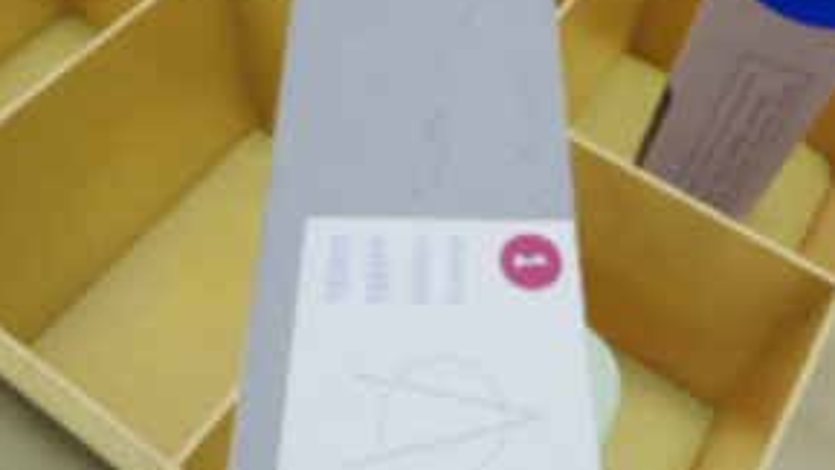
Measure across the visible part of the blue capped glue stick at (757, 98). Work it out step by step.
Actual size ≈ 3.5 cm
Edge pixels: (675, 62), (811, 123)
Size in the image = √((811 − 675)² + (123 − 62)²) = 149 px
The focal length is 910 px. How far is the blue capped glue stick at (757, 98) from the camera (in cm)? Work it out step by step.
Distance = focal length × actual size / size in the image = 910 × 3.5 / 149 = 21.4 cm
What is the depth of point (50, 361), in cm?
24.9
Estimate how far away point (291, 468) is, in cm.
10.2
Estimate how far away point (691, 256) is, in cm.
21.1
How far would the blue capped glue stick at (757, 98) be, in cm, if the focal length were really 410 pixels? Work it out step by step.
Distance = focal length × actual size / size in the image = 410 × 3.5 / 149 = 9.6 cm
